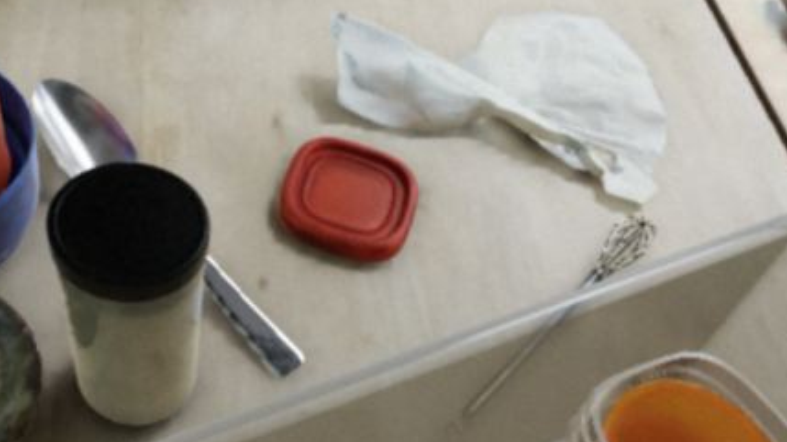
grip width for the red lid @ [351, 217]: 6.7 cm
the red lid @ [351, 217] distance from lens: 38.5 cm
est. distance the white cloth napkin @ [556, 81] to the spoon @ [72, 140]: 28.5 cm
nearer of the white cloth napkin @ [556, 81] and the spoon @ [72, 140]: the spoon
